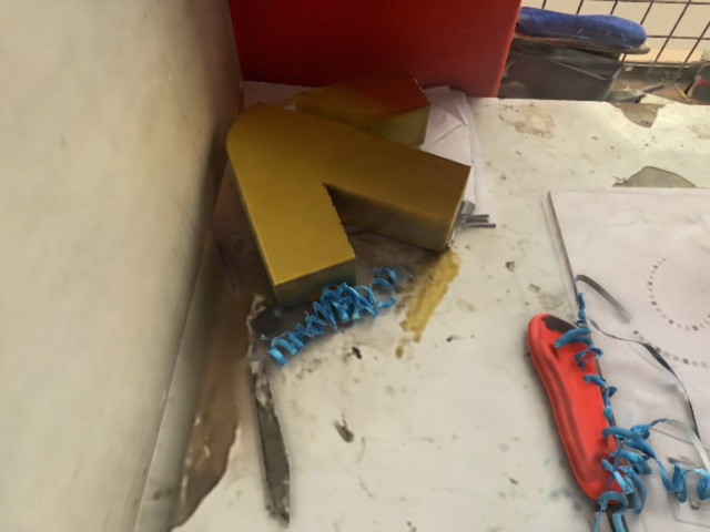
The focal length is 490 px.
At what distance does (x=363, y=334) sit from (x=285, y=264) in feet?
0.317

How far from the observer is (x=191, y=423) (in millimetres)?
400

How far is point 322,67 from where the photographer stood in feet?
2.069

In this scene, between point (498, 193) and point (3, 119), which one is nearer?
point (3, 119)

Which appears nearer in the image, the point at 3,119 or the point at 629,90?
the point at 3,119

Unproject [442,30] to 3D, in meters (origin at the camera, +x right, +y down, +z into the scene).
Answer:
(0.105, -0.285, 0.586)

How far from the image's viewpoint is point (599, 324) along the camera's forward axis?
455 millimetres

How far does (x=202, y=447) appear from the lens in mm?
390

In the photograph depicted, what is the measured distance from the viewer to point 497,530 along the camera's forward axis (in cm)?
35.9

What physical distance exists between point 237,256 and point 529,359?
0.985ft

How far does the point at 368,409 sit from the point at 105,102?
0.298 metres

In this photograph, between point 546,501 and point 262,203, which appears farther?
point 262,203

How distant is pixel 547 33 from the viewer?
690mm

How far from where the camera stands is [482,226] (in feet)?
1.727

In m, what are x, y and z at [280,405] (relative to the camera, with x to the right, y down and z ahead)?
(-0.063, 0.118, 0.411)

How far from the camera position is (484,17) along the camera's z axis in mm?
571

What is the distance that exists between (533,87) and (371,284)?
0.477 metres
